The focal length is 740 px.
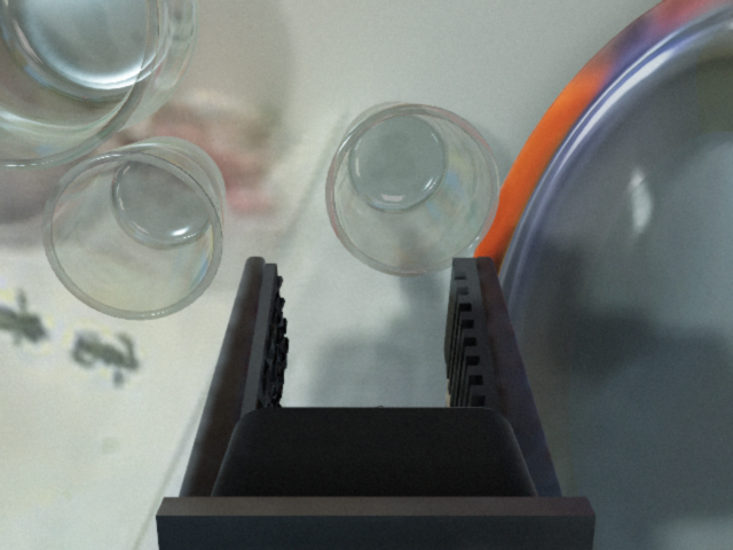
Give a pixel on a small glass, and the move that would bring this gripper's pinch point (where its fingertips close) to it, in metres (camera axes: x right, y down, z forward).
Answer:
[395, 193], offset (0.009, -0.034, 0.109)

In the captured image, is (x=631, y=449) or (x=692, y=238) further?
(x=631, y=449)

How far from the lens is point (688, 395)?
0.294 metres

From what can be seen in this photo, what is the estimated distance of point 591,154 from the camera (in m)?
0.257

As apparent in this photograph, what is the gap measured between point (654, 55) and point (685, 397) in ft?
0.461

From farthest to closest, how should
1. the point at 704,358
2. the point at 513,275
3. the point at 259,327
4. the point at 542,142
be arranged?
1. the point at 704,358
2. the point at 513,275
3. the point at 542,142
4. the point at 259,327

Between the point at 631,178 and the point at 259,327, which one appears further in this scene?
the point at 631,178

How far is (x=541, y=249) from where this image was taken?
0.879 ft

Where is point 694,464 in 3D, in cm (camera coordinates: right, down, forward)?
(13.6, 7.9, 30.6)

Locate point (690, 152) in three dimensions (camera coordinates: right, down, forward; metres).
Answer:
(0.114, -0.043, 0.260)

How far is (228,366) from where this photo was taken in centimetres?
11.4

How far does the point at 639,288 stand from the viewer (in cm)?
27.6

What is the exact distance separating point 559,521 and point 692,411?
0.923 feet

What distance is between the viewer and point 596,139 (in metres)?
0.255

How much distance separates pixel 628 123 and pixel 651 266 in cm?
5.5

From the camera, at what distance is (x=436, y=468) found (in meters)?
0.053

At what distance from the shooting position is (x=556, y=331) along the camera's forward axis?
28.0 centimetres

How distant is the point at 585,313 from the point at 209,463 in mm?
207
